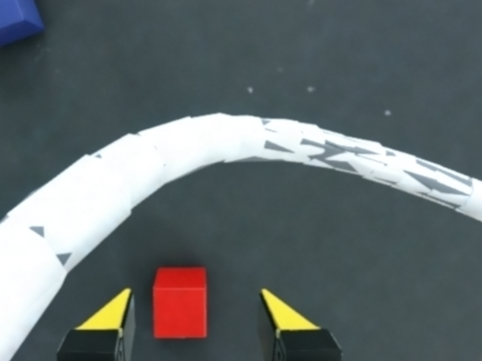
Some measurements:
How much left-right adjustment before the fingers are lined up with the red cube at [173, 299] (centimeters)? Just the number. Positive means right. Answer: -1.4
How far is the point at [252, 23] from my fingertips (centimeters)? Just the number. Answer: 16.3
Figure out whether the point at [58, 341] lies left or right of the hand. Answer: left
Gripper-to-point at [21, 26] alignment offset, please. Give it in centimeters. Just the number. Count right and up as positive. Answer: [-9.6, +13.8]
In the gripper frame, how far must I translate up or down so I'm aligned with the point at [58, 341] (centimeters)? Just the number. Count up as positive. Answer: -5.9
